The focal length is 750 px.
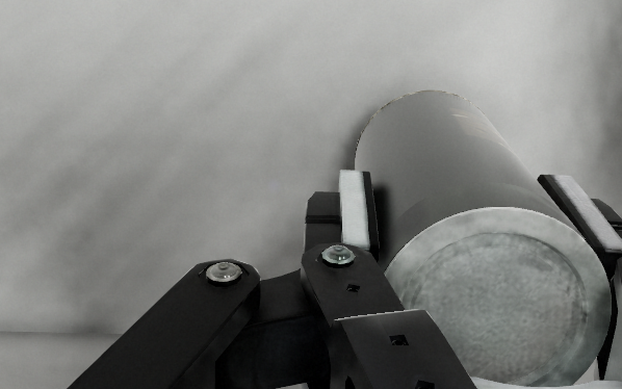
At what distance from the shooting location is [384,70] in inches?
8.69

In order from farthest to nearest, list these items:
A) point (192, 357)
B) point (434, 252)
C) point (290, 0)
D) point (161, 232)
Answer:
point (161, 232), point (290, 0), point (434, 252), point (192, 357)

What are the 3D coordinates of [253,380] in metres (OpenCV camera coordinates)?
(-0.009, 0.030, 0.120)

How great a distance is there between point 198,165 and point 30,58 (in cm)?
5.7

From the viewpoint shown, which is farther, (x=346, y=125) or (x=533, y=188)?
(x=346, y=125)

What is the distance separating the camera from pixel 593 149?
228mm

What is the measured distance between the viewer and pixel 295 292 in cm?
12.4

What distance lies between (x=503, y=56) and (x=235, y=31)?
0.079 m

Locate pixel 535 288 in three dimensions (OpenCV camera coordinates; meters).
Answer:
(0.038, 0.016, 0.125)

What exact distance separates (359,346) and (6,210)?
6.76 inches

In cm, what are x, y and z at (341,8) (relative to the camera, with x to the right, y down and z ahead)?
(0.9, -5.3, 21.6)

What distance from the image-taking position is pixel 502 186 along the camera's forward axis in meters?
0.130

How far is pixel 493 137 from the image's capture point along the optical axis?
16.7 centimetres

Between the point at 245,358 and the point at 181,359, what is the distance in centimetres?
2.1

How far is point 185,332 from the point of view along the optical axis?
0.104m

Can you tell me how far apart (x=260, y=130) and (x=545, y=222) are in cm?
12.1

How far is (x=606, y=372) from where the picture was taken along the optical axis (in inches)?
4.78

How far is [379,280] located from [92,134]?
13.6 centimetres

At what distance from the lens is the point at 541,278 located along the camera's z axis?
12.5 centimetres

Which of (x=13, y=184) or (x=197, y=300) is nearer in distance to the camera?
(x=197, y=300)

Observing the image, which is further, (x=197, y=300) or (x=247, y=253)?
(x=247, y=253)

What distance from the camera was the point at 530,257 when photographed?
0.123 meters

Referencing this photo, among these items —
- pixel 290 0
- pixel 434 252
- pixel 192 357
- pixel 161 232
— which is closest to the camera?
pixel 192 357
